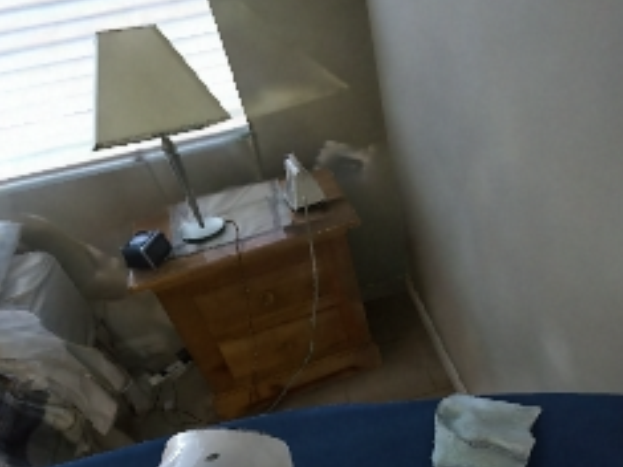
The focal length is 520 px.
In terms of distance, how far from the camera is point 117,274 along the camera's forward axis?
2051 millimetres

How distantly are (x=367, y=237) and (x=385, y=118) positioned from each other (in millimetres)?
473

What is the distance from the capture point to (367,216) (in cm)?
205.8

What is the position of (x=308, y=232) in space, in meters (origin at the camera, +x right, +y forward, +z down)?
(0.011, 1.517, 0.016)

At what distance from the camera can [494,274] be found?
106.5cm

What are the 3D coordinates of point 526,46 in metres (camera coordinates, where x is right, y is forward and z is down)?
(0.303, 0.736, -0.247)

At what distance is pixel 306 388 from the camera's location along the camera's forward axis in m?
1.838

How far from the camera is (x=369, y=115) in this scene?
1.876 meters

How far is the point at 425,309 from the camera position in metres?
1.978

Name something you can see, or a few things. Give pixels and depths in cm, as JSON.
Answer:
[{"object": "table lamp", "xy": [133, 102], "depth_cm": 132.3}, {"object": "wooden furniture", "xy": [269, 290], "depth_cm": 164.0}, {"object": "light blue cloth", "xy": [505, 439], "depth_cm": 49.2}, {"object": "alarm clock", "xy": [155, 245], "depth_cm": 154.9}]

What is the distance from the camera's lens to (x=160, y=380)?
2.084 m

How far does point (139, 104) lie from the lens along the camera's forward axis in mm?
1324

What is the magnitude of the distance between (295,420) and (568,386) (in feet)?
1.580

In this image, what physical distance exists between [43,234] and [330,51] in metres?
1.112
